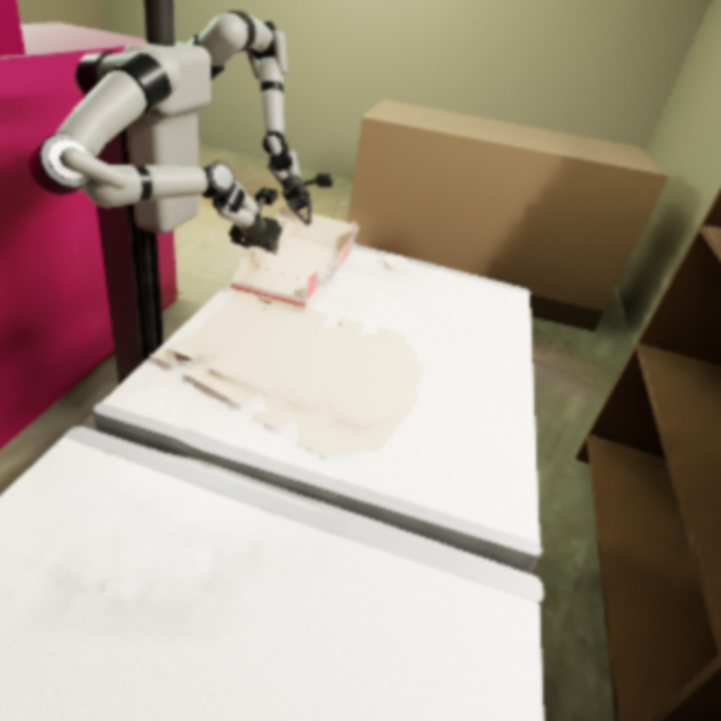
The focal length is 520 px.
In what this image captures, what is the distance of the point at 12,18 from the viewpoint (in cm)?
127.5

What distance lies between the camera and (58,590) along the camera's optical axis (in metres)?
0.601

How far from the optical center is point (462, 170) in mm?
2635

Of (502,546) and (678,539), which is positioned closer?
(502,546)

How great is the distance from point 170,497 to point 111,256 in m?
0.889

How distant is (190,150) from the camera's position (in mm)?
1200

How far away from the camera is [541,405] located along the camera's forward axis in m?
2.406

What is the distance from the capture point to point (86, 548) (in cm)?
64.4

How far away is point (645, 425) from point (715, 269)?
629mm

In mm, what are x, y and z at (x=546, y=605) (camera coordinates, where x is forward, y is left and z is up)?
(1654, -538, -704)

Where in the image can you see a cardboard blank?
(352, 372)

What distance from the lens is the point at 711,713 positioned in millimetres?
1078

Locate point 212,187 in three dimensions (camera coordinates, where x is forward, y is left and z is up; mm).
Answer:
(981, 297, 349)

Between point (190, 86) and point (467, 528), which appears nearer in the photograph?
point (467, 528)

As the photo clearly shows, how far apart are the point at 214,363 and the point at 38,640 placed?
482 millimetres

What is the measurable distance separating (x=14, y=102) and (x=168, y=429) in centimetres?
120.5

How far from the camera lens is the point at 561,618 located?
1.631m
